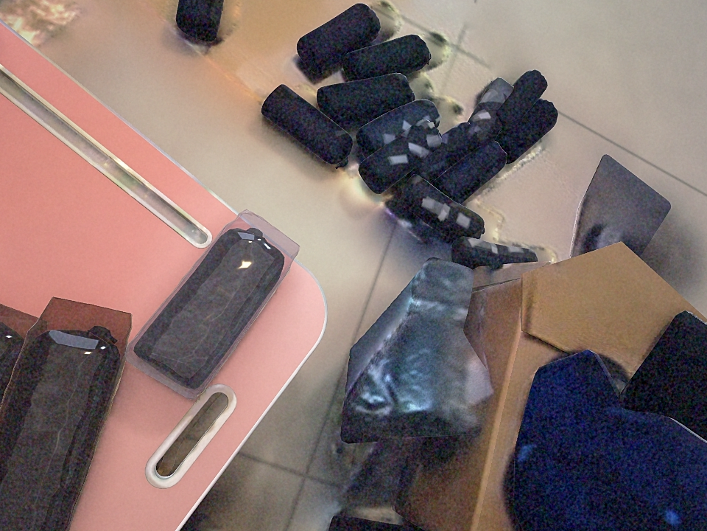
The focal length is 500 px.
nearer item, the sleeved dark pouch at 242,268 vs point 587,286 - the sleeved dark pouch at 242,268
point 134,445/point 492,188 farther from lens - point 492,188
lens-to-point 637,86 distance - 1105 millimetres
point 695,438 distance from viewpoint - 612 millimetres
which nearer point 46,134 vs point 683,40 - point 46,134
